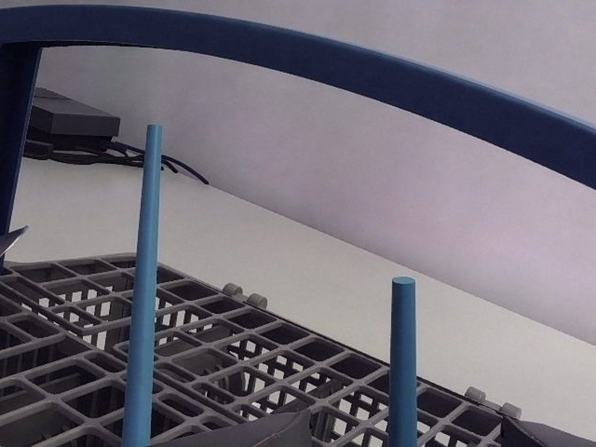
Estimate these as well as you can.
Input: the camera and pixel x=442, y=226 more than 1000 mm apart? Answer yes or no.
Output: no
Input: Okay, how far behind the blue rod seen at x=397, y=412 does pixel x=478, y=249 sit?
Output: 675 mm
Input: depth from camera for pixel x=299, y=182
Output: 947 mm
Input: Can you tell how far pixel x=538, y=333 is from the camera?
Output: 681 mm
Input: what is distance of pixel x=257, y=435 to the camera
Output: 87 mm
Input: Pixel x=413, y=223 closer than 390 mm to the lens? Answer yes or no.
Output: no
